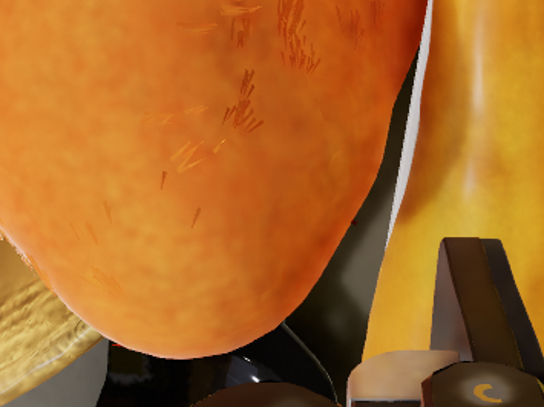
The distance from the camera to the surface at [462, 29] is 20 cm.
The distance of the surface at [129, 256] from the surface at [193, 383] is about 16 cm.
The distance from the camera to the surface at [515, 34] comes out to 19 cm.
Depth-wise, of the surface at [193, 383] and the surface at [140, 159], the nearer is the surface at [140, 159].
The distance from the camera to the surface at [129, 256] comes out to 18 cm.
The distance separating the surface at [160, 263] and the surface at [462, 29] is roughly 6 cm.
